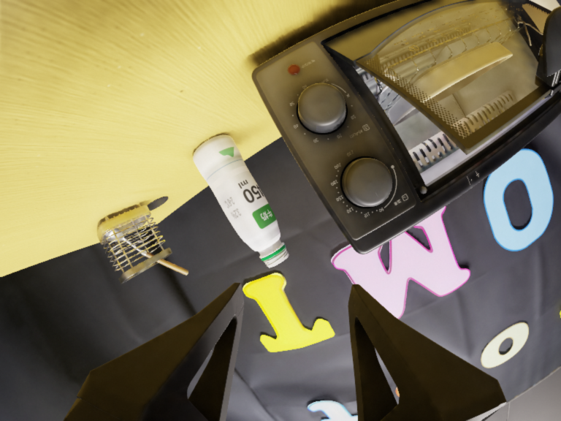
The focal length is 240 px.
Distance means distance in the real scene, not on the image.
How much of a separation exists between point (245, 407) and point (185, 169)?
109.0cm

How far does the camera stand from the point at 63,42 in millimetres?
65

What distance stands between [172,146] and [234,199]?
0.104 meters

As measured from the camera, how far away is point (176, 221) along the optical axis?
85.4 centimetres

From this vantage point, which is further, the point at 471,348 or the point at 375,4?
the point at 471,348

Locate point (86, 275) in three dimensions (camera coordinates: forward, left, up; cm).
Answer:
(64.6, 68.4, -22.8)

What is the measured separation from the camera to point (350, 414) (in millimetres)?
771

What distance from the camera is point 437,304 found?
1.963 feet

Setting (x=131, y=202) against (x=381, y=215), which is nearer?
(x=381, y=215)

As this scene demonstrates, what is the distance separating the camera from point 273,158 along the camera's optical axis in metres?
0.696

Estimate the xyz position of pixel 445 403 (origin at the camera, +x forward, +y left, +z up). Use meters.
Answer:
(0.029, -0.032, -0.037)

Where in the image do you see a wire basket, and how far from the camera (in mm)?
[131,215], 350 mm

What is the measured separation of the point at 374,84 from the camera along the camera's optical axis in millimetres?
340

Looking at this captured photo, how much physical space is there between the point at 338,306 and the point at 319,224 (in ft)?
0.867

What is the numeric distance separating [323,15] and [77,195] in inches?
12.32

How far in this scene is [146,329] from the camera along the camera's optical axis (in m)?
0.729

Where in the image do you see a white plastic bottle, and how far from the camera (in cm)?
(245,215), 31.2 cm

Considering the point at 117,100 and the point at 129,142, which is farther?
the point at 129,142

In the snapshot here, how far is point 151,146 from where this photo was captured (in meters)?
0.234
